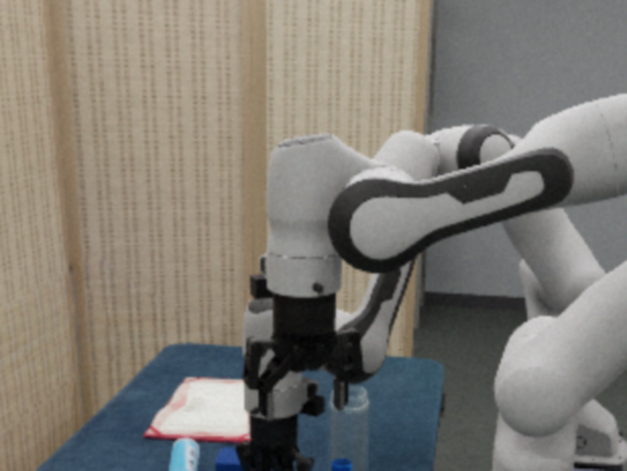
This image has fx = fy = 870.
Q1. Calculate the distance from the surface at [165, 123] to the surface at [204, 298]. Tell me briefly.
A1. Best guess: 0.49 m.

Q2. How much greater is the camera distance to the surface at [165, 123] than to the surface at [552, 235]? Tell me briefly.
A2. I'd say 0.82 m.

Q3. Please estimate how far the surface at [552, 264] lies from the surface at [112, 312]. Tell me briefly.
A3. Just about 1.34 m.

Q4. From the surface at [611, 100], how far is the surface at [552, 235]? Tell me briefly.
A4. About 0.59 m apart.

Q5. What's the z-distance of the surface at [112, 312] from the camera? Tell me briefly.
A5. Looks like 2.41 m.

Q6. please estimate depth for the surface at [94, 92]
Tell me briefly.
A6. Close to 2.29 m.

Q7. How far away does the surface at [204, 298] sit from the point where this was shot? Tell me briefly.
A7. Approximately 2.45 m.

